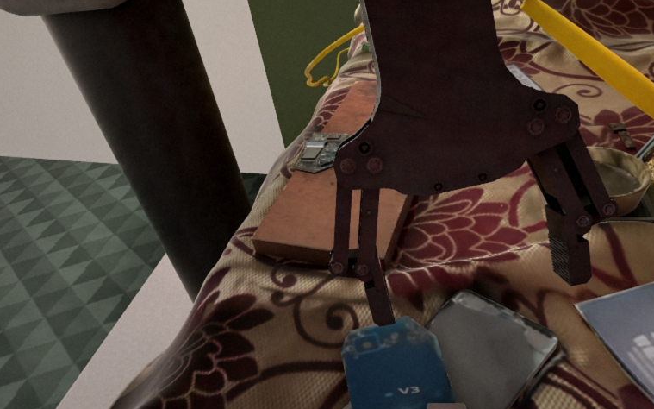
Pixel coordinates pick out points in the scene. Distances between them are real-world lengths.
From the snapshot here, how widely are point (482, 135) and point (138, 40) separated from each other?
36.6 cm

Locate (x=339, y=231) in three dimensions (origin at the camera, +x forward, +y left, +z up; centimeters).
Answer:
(18.3, -0.5, -1.1)

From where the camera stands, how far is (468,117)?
16.9 centimetres

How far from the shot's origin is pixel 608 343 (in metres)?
0.273

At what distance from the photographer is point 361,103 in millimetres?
523

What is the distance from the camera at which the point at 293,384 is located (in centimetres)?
28.8

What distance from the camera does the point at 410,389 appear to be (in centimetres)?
26.0

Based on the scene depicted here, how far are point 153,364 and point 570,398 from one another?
0.999 ft

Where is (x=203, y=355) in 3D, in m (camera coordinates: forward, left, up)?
(0.319, 0.084, -0.104)

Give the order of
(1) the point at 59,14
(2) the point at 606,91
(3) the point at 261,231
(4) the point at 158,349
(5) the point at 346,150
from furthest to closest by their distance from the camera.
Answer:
(4) the point at 158,349 → (2) the point at 606,91 → (1) the point at 59,14 → (3) the point at 261,231 → (5) the point at 346,150

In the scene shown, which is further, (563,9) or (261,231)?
(563,9)

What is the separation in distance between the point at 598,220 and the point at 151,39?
401 mm

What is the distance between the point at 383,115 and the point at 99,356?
82.4 cm

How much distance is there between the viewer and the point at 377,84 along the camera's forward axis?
18.7 centimetres

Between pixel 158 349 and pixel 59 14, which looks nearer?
pixel 59 14

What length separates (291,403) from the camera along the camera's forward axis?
27.8cm

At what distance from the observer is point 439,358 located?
271mm
